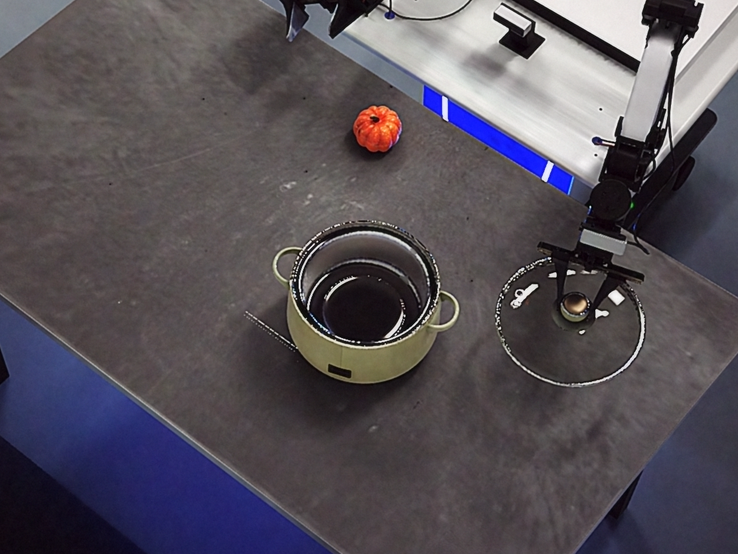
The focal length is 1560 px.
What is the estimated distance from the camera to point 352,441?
8.139ft

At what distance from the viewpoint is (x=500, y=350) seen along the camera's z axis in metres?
2.58

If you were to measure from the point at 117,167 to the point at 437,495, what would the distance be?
824 millimetres

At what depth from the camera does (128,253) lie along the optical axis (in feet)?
8.70

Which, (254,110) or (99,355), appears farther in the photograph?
(254,110)

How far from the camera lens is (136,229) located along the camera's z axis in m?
2.68

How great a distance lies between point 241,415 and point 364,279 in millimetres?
304

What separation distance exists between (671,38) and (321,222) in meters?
0.68

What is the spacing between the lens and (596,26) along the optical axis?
9.523ft

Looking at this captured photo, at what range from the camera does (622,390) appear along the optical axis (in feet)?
8.35

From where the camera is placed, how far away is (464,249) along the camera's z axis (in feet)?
8.79

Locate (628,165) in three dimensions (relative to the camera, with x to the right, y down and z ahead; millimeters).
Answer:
(400, -172, 2411)

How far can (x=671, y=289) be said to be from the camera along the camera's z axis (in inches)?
104.40

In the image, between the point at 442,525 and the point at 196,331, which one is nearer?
the point at 442,525

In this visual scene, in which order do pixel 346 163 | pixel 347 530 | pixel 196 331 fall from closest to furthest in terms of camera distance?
pixel 347 530
pixel 196 331
pixel 346 163

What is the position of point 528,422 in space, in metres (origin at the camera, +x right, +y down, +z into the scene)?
(0.256, 0.233, 2.509)

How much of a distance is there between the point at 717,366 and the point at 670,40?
0.55m
